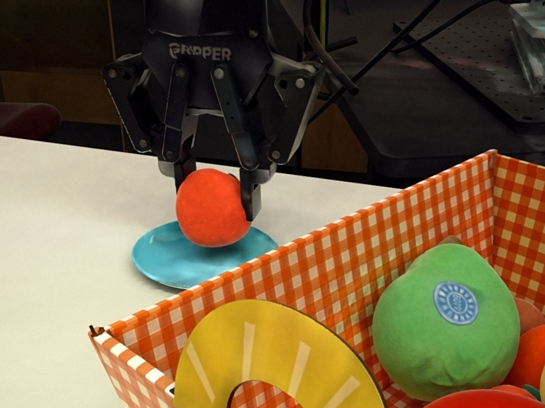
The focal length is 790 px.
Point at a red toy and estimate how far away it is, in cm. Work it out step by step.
Position in the image: (206, 196)
Edge pixels: (199, 169), (221, 246)
Apparent size = sqrt((221 - 199)^2 + (246 - 169)^2) = 80 px
Actual size ≈ 5.2 cm
Depth = focal length * actual size / apparent size = 790 * 5.2 / 80 = 51.4 cm
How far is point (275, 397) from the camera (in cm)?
34.3
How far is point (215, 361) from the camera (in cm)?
23.7
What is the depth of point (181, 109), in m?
0.482
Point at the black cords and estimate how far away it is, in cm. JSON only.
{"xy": [305, 12], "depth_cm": 94.7}
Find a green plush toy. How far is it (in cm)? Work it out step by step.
Position in the image: (455, 320)
Edge pixels: (394, 382), (502, 279)
Apparent size = sqrt((502 - 394)^2 + (382 - 279)^2) = 149 px
Actual size ≈ 6.5 cm
Depth = focal length * actual size / apparent size = 790 * 6.5 / 149 = 34.5 cm
